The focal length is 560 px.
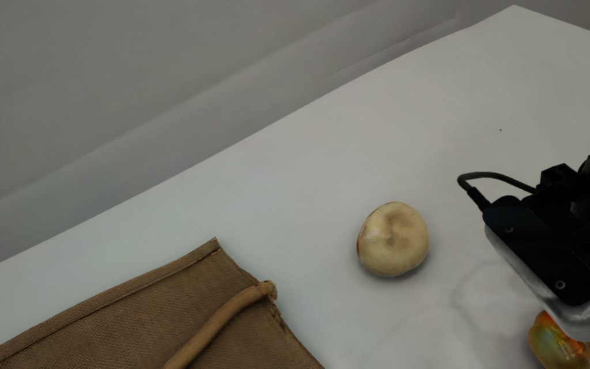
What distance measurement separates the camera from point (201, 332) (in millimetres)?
479

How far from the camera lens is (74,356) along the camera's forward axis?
501 millimetres

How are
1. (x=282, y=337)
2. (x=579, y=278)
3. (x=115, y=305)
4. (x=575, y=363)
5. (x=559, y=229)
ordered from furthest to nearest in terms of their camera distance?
1. (x=115, y=305)
2. (x=282, y=337)
3. (x=575, y=363)
4. (x=559, y=229)
5. (x=579, y=278)

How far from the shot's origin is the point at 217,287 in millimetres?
529

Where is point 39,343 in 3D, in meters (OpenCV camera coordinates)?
(-0.235, 0.146, 0.512)

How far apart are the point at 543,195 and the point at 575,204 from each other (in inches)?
1.11

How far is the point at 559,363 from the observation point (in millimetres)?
407

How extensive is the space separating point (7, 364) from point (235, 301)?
21.3 cm

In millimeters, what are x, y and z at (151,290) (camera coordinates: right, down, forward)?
(-141, 104, 547)

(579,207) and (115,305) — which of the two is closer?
(579,207)

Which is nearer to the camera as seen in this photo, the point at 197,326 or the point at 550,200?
the point at 550,200

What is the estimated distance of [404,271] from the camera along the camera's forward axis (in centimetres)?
51.2

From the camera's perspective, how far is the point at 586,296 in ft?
0.94

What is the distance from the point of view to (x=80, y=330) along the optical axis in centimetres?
52.0

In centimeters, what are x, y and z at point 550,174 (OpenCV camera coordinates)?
(18.8, -0.7, 40.9)

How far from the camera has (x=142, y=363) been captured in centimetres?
48.6

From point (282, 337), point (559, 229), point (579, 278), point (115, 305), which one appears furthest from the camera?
point (115, 305)

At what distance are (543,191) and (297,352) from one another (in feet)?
0.78

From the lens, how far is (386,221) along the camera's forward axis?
52.1 cm

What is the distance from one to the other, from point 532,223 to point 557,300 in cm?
4.8

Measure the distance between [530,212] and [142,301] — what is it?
0.37m
